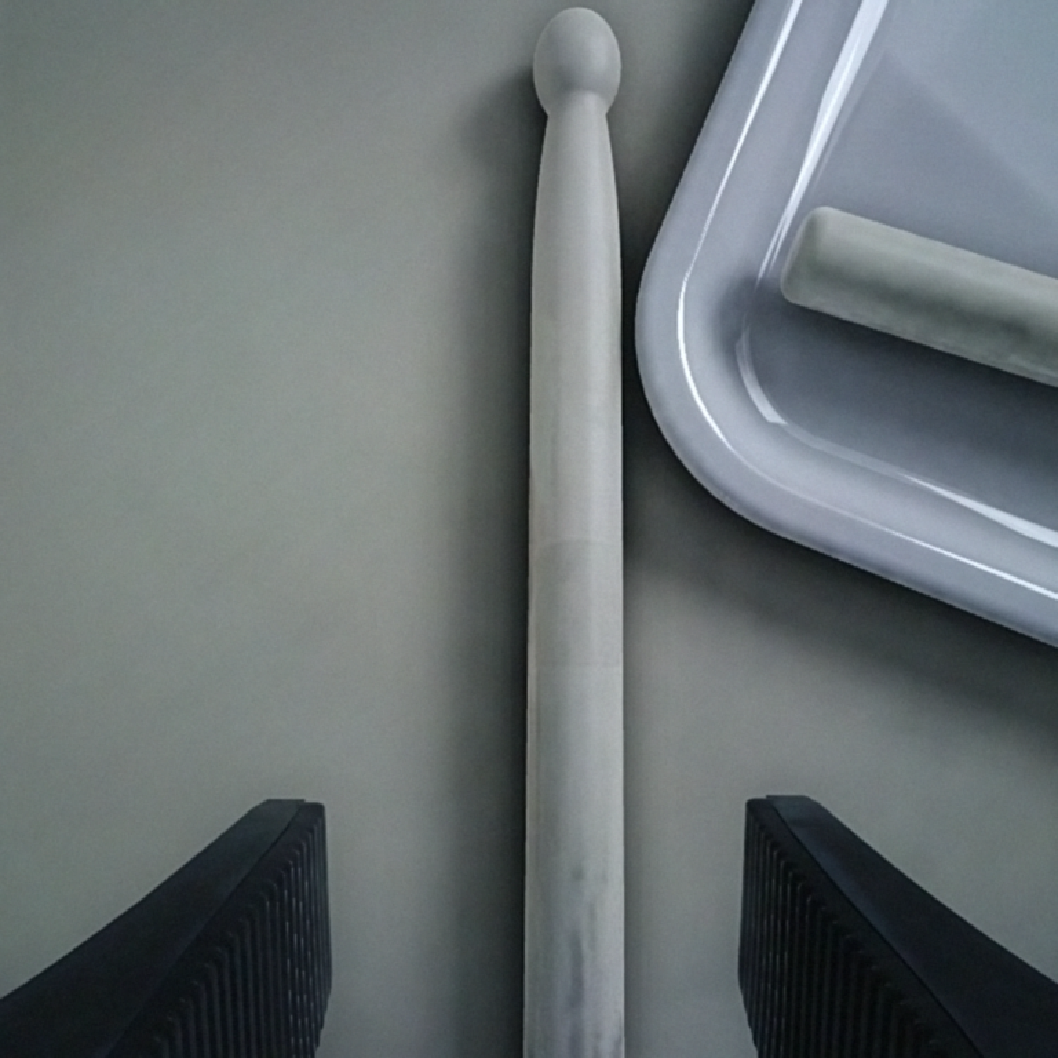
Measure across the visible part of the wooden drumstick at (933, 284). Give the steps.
True size ≈ 1.4 cm
Opposite edges: (915, 341), (946, 245)
Apparent size = √((946 − 915)² + (341 − 245)²) = 101 px
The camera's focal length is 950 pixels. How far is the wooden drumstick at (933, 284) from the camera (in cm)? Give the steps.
Depth = focal length × true size ÷ apparent size = 950 × 1.4 ÷ 101 = 13.2 cm
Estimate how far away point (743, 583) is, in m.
0.15
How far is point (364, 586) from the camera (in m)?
0.15
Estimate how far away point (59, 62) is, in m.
0.16
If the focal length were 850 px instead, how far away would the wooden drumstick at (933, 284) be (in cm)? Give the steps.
Depth = focal length × true size ÷ apparent size = 850 × 1.4 ÷ 101 = 11.8 cm
